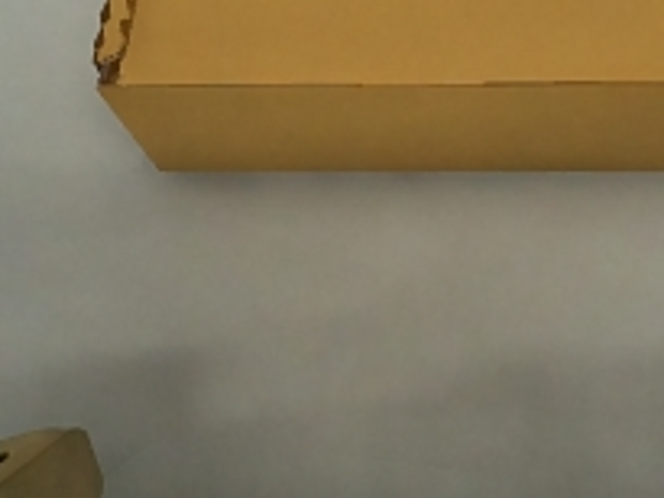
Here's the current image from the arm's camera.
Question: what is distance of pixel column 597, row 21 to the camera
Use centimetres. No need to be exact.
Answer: Approximately 14 cm.

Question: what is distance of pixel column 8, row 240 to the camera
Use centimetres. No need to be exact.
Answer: Approximately 19 cm.

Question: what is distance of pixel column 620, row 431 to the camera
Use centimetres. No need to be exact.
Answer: Approximately 15 cm.

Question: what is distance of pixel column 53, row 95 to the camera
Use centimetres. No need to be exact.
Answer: Approximately 21 cm.

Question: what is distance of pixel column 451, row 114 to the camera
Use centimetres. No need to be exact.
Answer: Approximately 15 cm.

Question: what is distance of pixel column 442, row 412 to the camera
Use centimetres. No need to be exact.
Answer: Approximately 15 cm.

